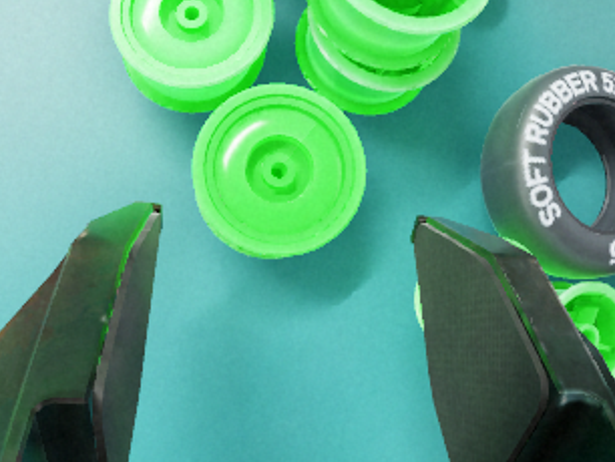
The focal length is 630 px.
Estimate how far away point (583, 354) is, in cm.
6.3
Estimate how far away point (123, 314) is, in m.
0.07
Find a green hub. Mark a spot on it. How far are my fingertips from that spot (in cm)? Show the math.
Where the fingertips would meet: pixel (296, 221), depth ≈ 11.0 cm
Green hub: pixel (264, 141), depth ≈ 12.5 cm
Ahead = object depth − fingertip depth = 12.5 − 11.0 = 1.5 cm
Right of the fingertips ≈ -0.5 cm
Down from the fingertips ≈ -1.4 cm
Straight-line distance = √(ahead² + right² + down²) = √(1.5² + (-0.5)² + (-1.4)²) = 2.1 cm
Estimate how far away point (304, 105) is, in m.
0.12
